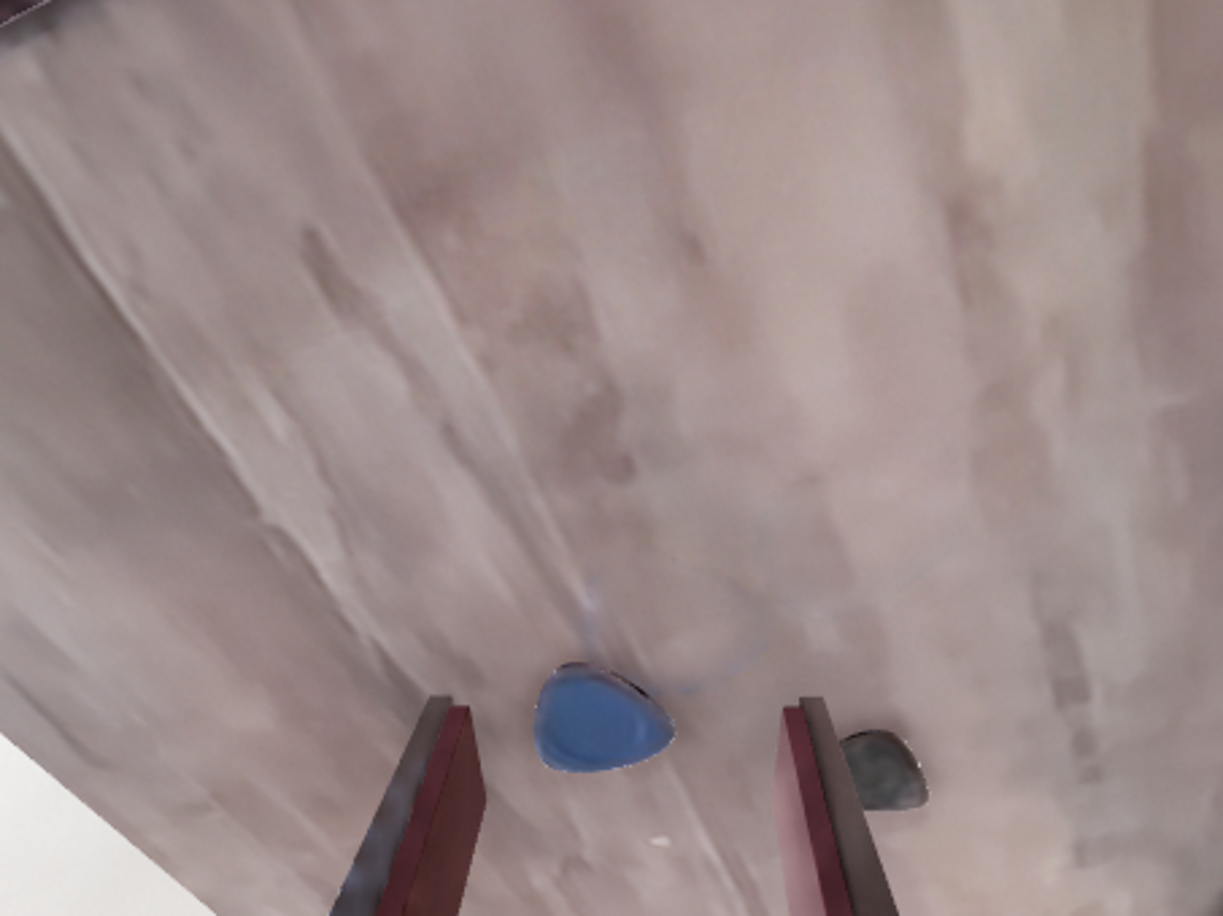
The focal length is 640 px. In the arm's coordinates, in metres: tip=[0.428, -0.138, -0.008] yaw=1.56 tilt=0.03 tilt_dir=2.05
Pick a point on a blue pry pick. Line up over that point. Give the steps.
Blue pry pick: at (573, 701)
Spot straight below the gripper: (630, 641)
Offset right in the picture ≈ -0.012 m
Offset up in the picture ≈ -0.013 m
Picture right, in the arm's axes = (cos(yaw), sin(yaw)) = (cos(1.56), sin(1.56)) = (0.011, 1.000)
Picture up, in the arm's axes = (-sin(yaw), cos(yaw)) = (-1.000, 0.011)
Move = offset right × picture right + offset up × picture up = -0.012 × (0.011, 1.000) + (-0.013) × (-1.000, 0.011) = (0.013, -0.012) m
New position = tip + move = (0.428, -0.138) + (0.013, -0.012) = (0.441, -0.150) m
Distance to move = √(0.013² + (-0.012)²) = 0.018 m
Lined up before the move (within 0.02 m)? 0.018 < 0.02, so yes
